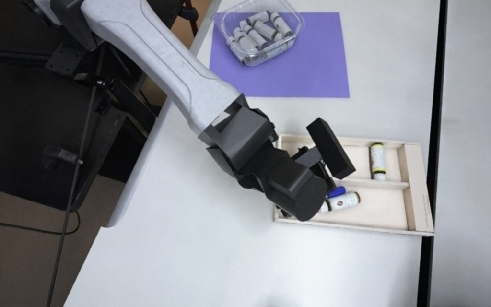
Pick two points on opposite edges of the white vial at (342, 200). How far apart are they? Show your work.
Physical size: about 6.4 cm
Opposite edges: (327, 205), (359, 196)
Size in pixels = sqrt((359 - 327)^2 + (205 - 196)^2) = 33 px
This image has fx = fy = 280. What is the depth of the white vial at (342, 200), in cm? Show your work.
Depth = focal length * physical size / size in pixels = 280 * 6.4 / 33 = 54.3 cm
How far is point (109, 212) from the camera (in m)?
1.287
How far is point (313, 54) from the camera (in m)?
0.685
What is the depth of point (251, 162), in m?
0.359
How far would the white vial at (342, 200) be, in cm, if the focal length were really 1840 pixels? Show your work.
Depth = focal length * physical size / size in pixels = 1840 * 6.4 / 33 = 356.8 cm
